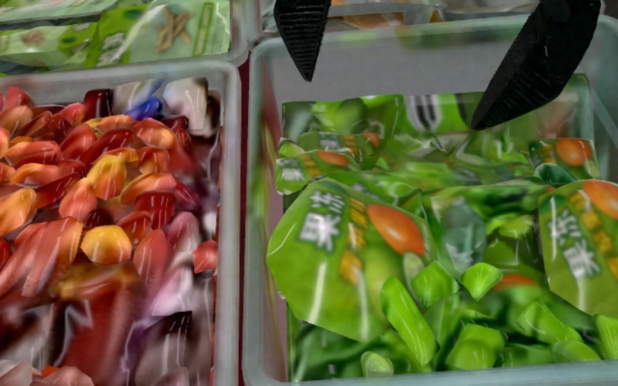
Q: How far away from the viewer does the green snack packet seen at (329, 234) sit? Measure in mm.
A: It's roughly 392 millimetres from the lens.
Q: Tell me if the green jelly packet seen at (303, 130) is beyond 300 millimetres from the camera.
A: Yep.
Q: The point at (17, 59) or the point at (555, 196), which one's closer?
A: The point at (555, 196) is nearer the lens.
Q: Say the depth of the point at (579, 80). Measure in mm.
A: It's 536 millimetres away.
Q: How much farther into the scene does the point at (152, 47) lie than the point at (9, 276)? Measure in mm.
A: 197 millimetres.
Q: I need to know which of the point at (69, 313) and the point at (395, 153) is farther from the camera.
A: The point at (395, 153) is further.
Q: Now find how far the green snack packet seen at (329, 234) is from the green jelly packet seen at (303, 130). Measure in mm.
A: About 166 millimetres apart.
